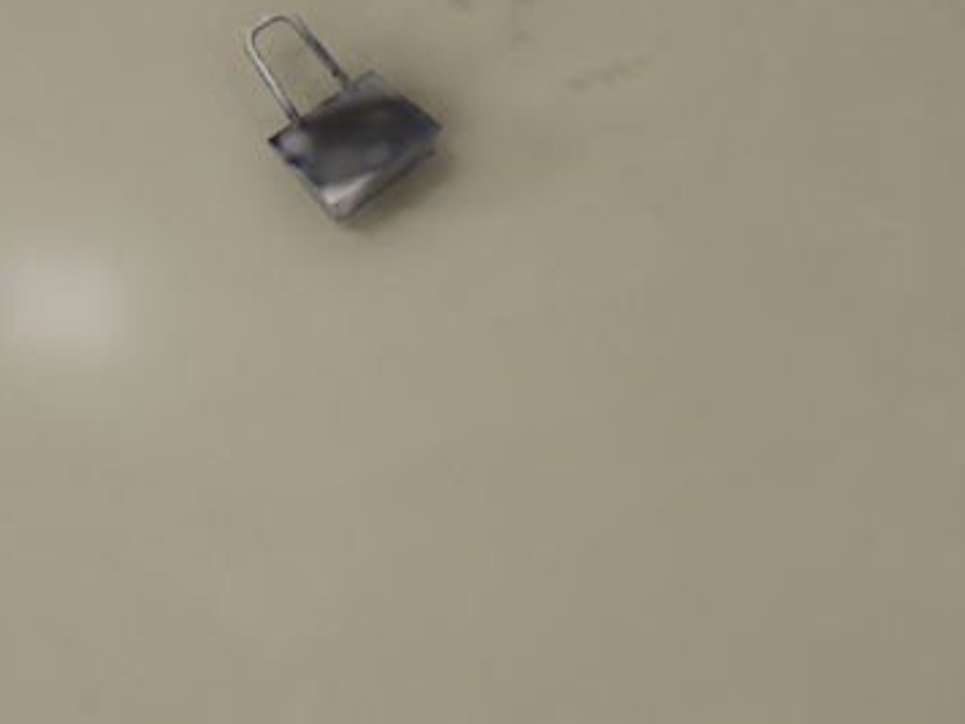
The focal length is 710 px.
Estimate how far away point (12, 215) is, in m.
0.080
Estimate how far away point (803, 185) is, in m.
0.099
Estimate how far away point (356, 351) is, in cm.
8.5
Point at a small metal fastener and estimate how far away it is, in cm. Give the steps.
Position in the image: (383, 139)
Endpoints: (257, 19), (395, 184)
Apparent size = sqrt((395 - 257)^2 + (184 - 19)^2) = 215 px
Physical size: about 2.4 cm
Depth = focal length * physical size / apparent size = 710 * 2.4 / 215 = 7.9 cm
